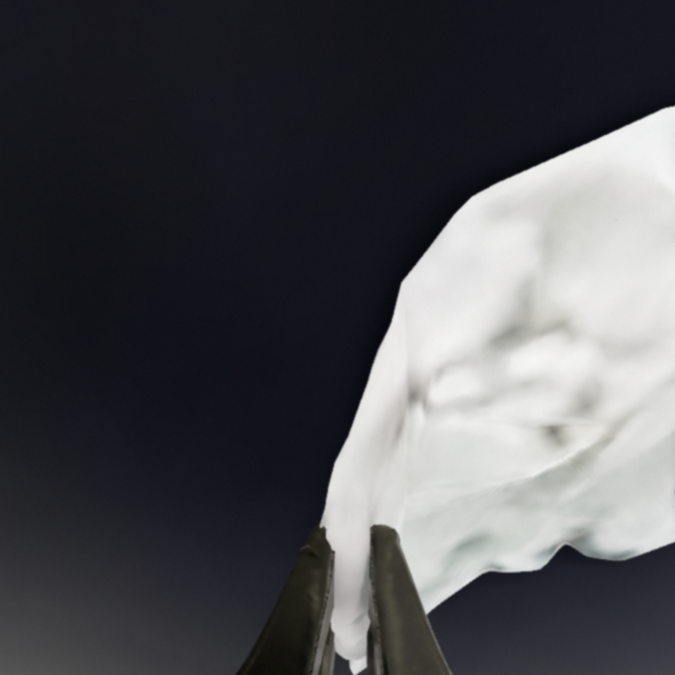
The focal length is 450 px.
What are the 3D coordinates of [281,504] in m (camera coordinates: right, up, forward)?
(-0.017, -0.051, 0.138)

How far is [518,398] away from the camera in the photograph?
0.341 feet

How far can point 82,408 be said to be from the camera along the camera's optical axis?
0.123 metres

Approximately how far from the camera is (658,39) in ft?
0.244

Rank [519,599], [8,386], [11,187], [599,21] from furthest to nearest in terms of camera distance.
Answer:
1. [519,599]
2. [8,386]
3. [11,187]
4. [599,21]

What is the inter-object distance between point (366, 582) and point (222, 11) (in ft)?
0.342

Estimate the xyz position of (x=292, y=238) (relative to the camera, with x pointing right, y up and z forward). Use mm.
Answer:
(-10, 21, 96)

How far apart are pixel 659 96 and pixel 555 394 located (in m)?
0.063

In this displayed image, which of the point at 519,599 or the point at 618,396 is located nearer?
the point at 618,396

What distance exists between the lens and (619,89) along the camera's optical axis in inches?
3.10

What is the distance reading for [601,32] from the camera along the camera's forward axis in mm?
75

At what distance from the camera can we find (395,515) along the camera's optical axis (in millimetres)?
107

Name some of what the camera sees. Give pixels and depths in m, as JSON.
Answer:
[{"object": "white rag", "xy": [555, 302], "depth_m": 0.093}]

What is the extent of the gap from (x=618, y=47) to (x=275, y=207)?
0.069 meters

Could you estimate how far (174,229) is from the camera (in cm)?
9.7

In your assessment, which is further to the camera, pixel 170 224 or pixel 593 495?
pixel 593 495

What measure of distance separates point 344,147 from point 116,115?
44mm

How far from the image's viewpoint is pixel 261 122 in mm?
85
